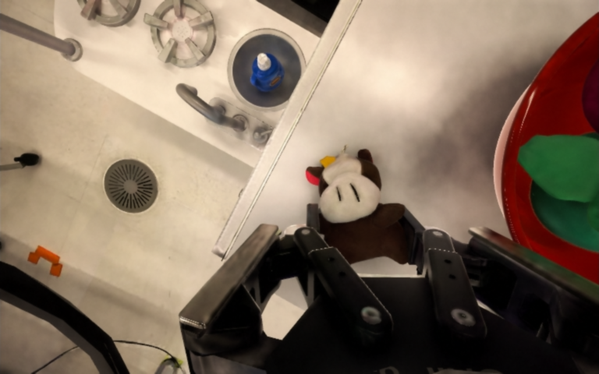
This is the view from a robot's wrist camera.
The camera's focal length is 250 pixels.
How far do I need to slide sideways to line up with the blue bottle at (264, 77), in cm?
It's 12 cm left.
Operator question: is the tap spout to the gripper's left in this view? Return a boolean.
true
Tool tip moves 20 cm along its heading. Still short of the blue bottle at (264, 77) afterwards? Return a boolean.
true
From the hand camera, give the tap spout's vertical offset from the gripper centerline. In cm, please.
Looks like 6 cm up.
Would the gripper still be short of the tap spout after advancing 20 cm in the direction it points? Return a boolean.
true
